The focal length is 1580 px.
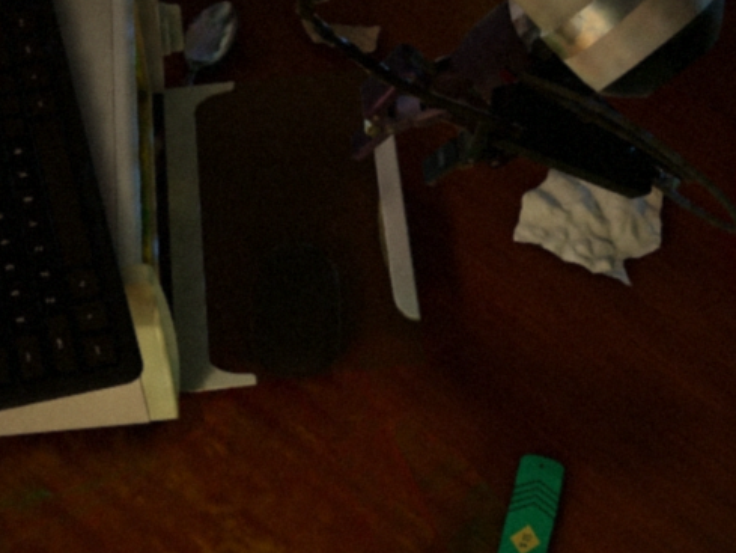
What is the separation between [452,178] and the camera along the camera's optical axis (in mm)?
1279

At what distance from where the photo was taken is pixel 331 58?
4.414 feet

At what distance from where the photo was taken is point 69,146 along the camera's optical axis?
3.346 feet

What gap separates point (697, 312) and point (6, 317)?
21.28 inches

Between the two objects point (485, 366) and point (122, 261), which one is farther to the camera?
point (485, 366)

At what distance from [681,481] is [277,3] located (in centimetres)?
54.6

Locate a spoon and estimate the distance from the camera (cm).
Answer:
[206,47], 134.9 cm

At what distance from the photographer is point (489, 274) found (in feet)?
4.036

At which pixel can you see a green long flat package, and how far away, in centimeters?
(527,499), 111.8 centimeters

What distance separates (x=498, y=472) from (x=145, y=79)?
41.9cm

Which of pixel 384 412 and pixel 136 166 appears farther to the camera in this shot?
pixel 384 412

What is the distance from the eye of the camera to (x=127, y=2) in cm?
110.9

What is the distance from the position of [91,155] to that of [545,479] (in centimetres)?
39.2

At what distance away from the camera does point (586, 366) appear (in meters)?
1.187

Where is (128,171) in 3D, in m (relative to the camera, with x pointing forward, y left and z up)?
(1.029, 0.155, 0.068)

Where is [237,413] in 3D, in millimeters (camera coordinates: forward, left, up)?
(1165, 96, -101)

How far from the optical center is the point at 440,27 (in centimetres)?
136.4

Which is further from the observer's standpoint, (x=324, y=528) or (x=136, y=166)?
(x=324, y=528)

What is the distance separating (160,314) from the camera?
39.83 inches
